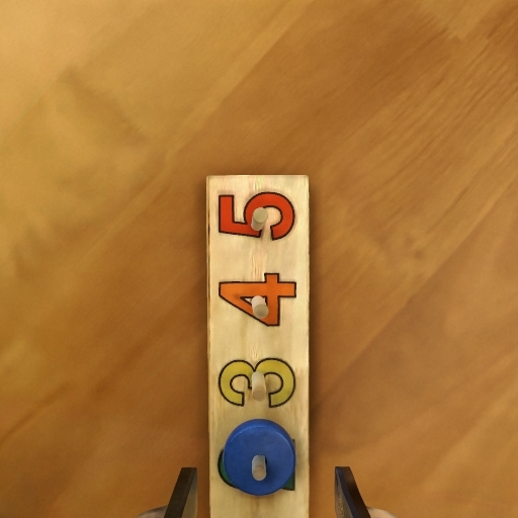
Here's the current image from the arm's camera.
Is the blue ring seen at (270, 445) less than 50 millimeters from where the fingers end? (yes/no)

Yes.

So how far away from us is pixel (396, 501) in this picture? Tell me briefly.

The camera is 229 millimeters from pixel (396, 501).

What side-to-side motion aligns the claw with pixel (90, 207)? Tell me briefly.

I'd say 98 millimeters to the left.

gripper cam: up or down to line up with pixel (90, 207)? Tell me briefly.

I'd say up.

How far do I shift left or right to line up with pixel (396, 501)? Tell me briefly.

I'd say 76 millimeters to the right.

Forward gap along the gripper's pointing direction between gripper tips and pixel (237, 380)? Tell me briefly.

Roughly 29 millimeters.

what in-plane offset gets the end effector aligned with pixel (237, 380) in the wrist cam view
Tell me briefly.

Shift 15 millimeters to the left and 37 millimeters up.

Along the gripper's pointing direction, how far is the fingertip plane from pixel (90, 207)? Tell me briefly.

Still 41 millimeters.

